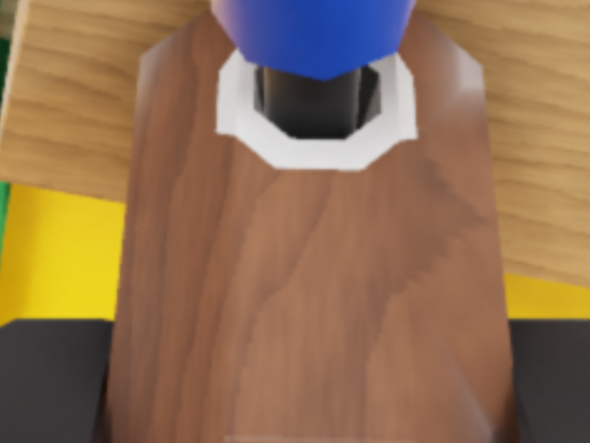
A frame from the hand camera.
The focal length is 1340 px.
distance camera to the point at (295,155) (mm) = 110
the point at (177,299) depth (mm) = 106
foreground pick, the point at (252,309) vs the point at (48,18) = point at (252,309)
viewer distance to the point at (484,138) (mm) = 124
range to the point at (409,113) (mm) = 115
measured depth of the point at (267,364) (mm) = 98
